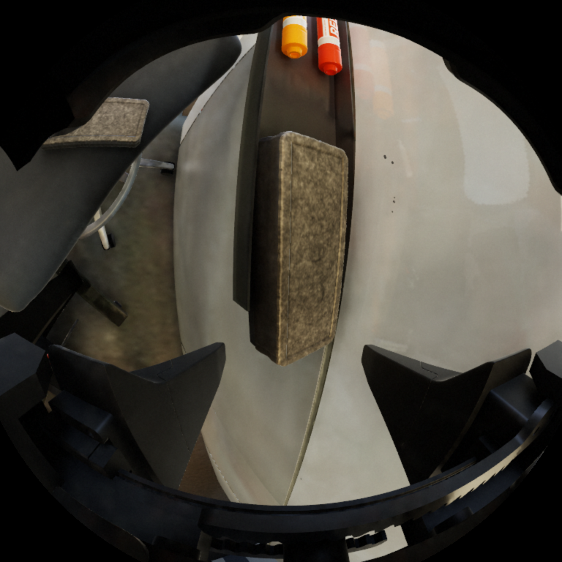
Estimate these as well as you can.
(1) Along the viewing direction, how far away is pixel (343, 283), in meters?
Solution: Roughly 0.16 meters.
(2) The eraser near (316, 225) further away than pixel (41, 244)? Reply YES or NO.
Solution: NO
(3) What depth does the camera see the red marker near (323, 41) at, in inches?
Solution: Depth: 4 inches.
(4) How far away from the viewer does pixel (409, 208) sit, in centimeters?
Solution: 11 centimeters.
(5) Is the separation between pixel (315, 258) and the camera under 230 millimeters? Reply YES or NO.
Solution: YES
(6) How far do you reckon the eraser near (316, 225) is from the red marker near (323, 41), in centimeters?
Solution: Estimated: 16 centimeters.
